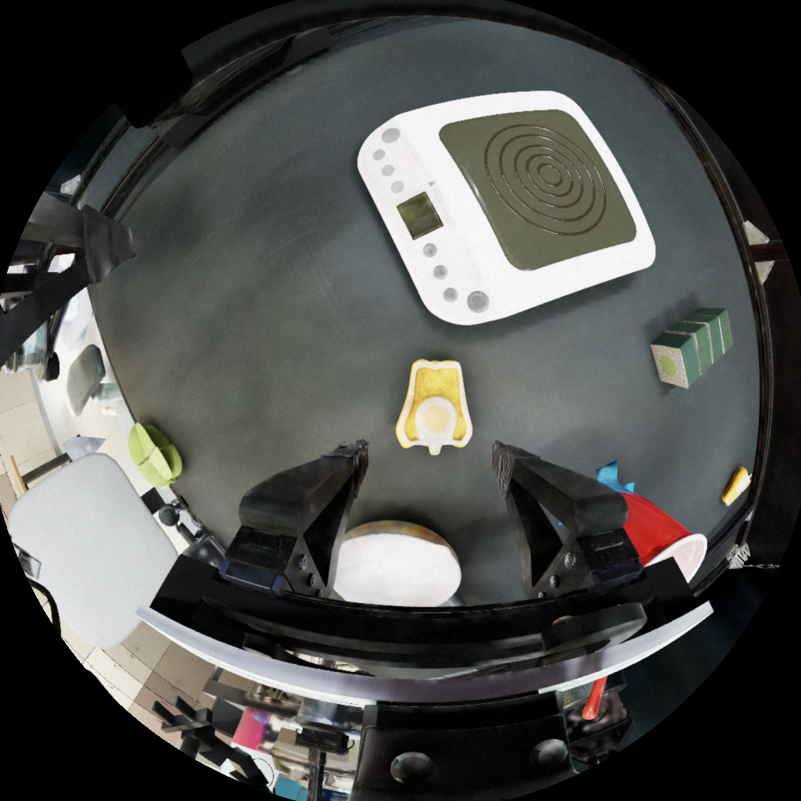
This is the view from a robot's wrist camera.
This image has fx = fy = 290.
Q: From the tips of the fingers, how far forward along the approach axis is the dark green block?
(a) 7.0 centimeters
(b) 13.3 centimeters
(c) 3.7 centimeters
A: c
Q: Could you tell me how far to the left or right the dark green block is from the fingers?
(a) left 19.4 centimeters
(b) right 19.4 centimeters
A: b
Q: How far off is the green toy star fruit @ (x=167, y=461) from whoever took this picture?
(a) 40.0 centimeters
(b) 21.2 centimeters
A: b
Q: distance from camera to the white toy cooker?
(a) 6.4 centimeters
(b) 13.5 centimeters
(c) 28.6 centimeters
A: b
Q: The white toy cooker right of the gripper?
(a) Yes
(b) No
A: a
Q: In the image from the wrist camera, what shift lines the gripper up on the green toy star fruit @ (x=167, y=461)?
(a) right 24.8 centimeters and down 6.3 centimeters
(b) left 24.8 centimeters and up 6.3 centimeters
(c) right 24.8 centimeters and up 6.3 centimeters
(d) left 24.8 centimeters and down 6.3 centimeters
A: d
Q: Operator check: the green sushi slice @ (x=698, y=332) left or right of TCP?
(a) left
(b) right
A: b
